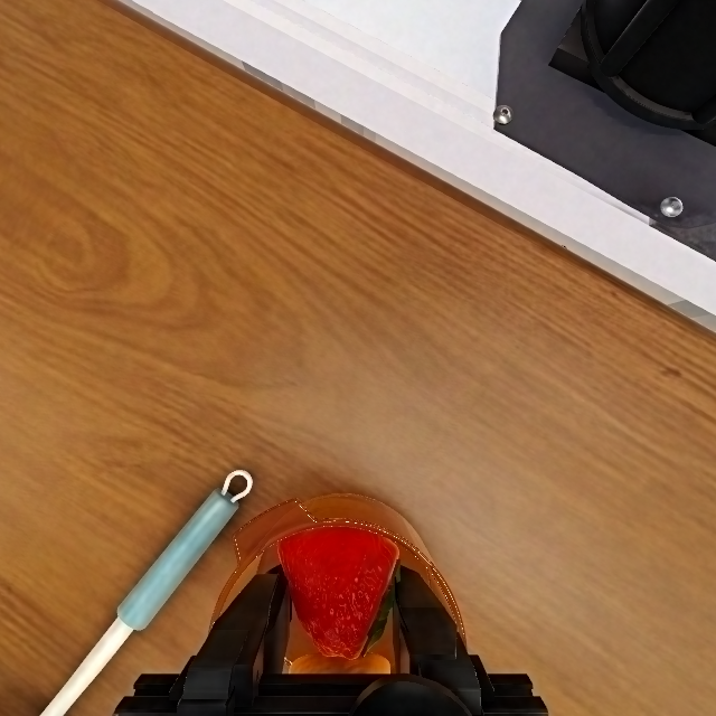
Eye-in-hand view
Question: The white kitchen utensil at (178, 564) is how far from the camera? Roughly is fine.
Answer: About 0.13 m.

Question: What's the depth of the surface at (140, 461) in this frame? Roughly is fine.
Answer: About 0.15 m.

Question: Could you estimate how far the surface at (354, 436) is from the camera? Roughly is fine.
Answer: About 0.15 m.

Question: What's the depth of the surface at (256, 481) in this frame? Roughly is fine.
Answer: About 0.15 m.

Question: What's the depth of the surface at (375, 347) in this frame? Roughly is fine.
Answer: About 0.16 m.

